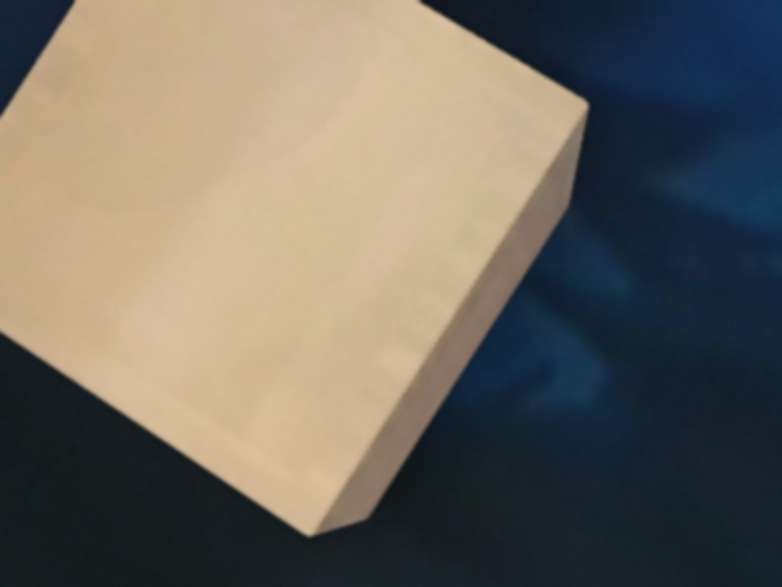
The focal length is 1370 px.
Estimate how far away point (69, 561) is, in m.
0.217
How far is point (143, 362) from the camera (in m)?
0.158
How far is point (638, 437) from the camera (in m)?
0.208
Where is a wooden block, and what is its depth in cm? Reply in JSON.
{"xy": [236, 282], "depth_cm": 15.8}
